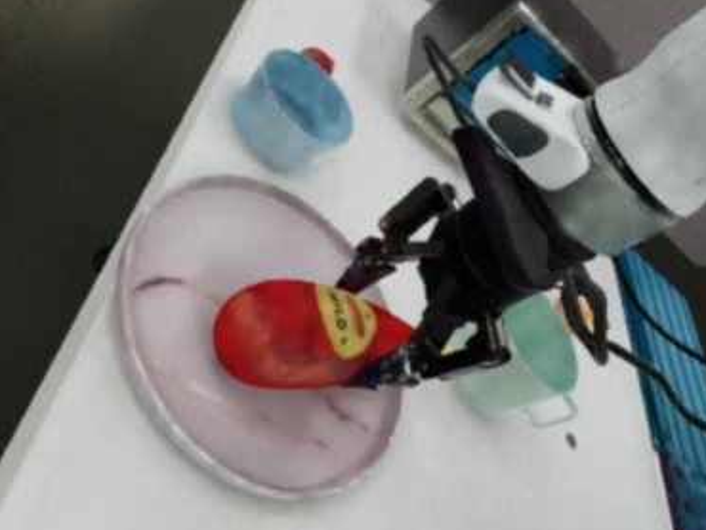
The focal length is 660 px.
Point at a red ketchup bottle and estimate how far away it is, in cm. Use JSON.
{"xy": [329, 342], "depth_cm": 46.0}
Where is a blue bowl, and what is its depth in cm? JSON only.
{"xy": [304, 122], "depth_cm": 70.6}
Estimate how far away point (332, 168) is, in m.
0.709
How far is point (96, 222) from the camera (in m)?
1.170
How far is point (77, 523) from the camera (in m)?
0.367
